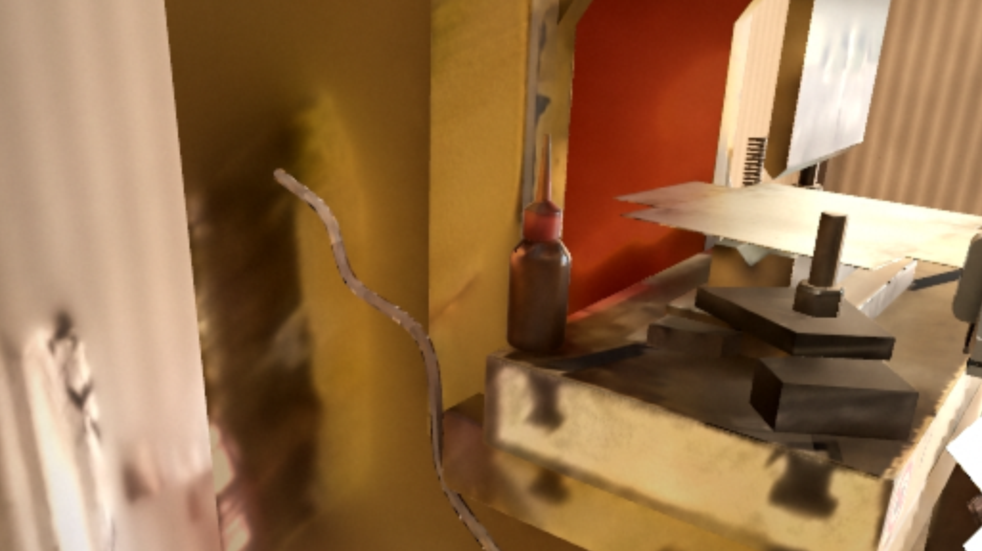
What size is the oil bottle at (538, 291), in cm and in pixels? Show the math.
Physical size ≈ 7.3 cm
Opposite edges: (535, 351), (541, 241)
Size in the image = √((541 - 535)² + (351 - 241)²) = 110 px
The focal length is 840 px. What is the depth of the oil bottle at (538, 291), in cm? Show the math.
Distance = focal length · physical size / size in the image = 840 · 7.3 / 110 = 55.7 cm
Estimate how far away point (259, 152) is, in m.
0.762
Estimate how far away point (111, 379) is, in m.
1.338
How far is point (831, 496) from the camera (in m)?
0.435
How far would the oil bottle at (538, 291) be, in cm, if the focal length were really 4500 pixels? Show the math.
Distance = focal length · physical size / size in the image = 4500 · 7.3 / 110 = 298.6 cm
